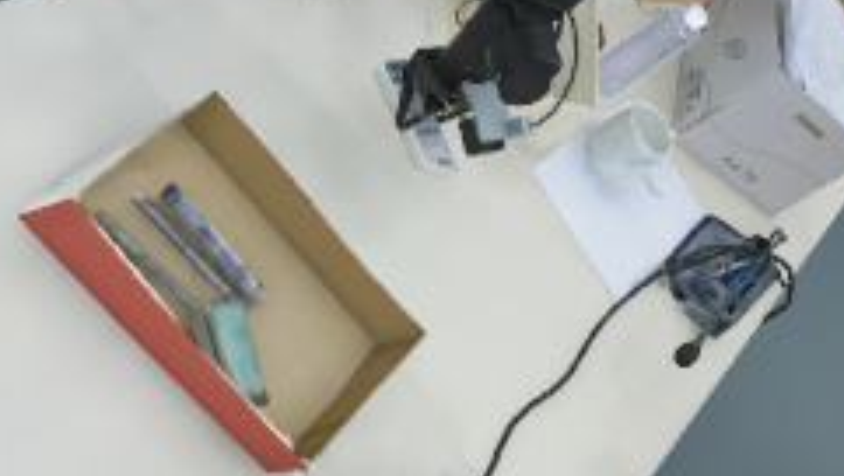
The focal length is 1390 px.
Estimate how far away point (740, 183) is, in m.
2.154
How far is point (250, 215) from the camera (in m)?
1.464
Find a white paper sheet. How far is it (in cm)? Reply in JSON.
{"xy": [625, 250], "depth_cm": 190.1}
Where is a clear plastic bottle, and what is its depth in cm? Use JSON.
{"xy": [625, 68], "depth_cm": 189.3}
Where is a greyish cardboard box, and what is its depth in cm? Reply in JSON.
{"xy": [747, 134], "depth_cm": 207.6}
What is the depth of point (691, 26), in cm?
184.1
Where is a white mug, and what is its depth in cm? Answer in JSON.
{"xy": [625, 131], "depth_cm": 187.0}
